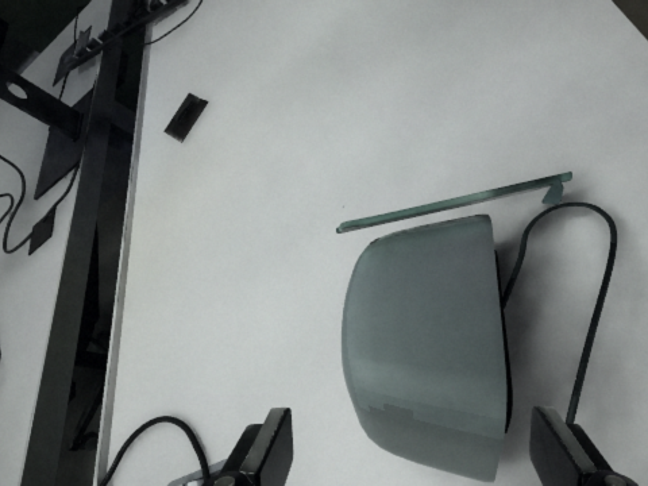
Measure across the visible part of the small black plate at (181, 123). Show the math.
True size ≈ 7.6 cm
Edge pixels: (172, 137), (198, 98)
Size in pixels = √((198 - 172)² + (137 - 98)²) = 47 px
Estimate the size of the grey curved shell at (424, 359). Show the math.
True size ≈ 14.7 cm
Edge pixels: (410, 228), (437, 469)
Size in pixels = √((437 - 410)² + (469 - 228)²) = 243 px
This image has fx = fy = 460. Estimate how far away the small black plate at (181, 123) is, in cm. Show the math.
Depth = focal length × true size / size in pixels = 460 × 7.6 / 47 = 74.4 cm
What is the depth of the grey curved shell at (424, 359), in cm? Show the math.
Depth = focal length × true size / size in pixels = 460 × 14.7 / 243 = 27.8 cm
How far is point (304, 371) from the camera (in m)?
0.427
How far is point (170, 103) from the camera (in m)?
0.803
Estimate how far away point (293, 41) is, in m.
0.665
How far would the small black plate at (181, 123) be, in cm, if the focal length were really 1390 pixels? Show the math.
Depth = focal length × true size / size in pixels = 1390 × 7.6 / 47 = 224.8 cm
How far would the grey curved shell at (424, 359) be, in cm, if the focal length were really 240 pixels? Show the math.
Depth = focal length × true size / size in pixels = 240 × 14.7 / 243 = 14.5 cm
